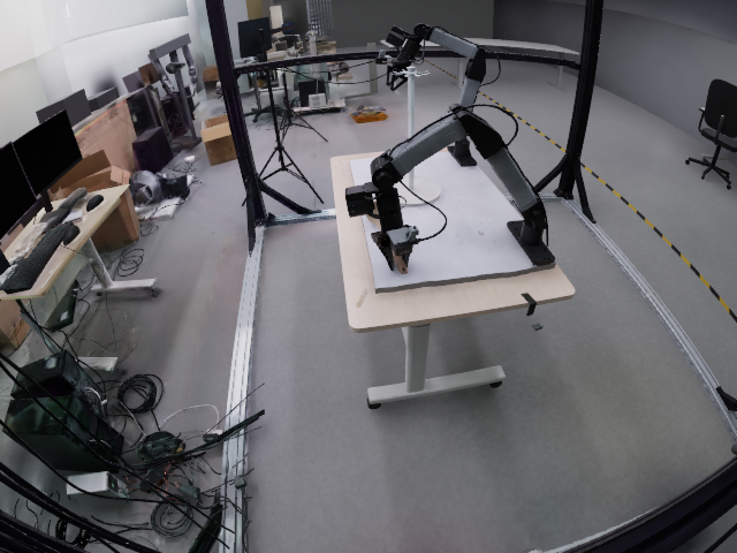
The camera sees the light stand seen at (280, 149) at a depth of 2.43 m.
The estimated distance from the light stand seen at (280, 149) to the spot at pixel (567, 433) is 2.34 m.
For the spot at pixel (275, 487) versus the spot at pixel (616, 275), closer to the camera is the spot at pixel (275, 487).
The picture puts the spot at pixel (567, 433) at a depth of 1.19 m.
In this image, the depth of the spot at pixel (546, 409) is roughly 1.29 m.
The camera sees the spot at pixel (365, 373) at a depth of 1.48 m.
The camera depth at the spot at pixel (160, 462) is 1.13 m.
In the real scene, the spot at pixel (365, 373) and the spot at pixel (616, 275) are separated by 1.51 m, point to point.
